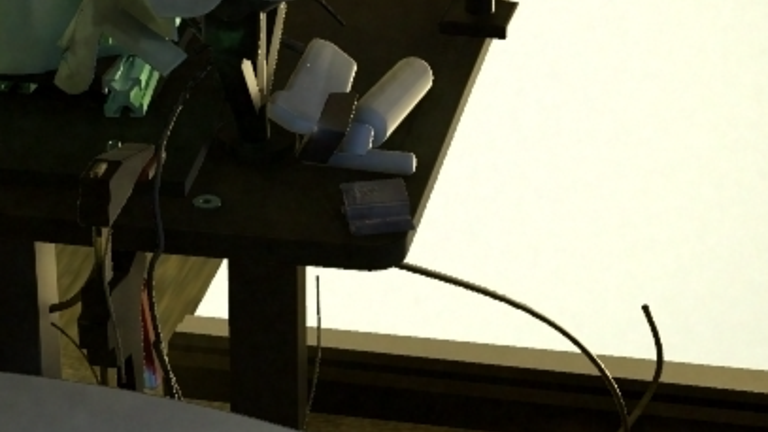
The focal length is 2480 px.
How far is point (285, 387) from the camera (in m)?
2.774
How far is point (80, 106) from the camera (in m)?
1.816
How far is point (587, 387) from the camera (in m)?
2.923
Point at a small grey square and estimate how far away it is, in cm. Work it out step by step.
Pixel: (367, 206)
Edge pixels: (341, 210), (409, 204)
Size in pixels = √((409 − 341)² + (210 − 204)²) = 68 px
True size ≈ 4.7 cm
Depth = focal length × true size / size in pixels = 2480 × 4.7 / 68 = 171.4 cm
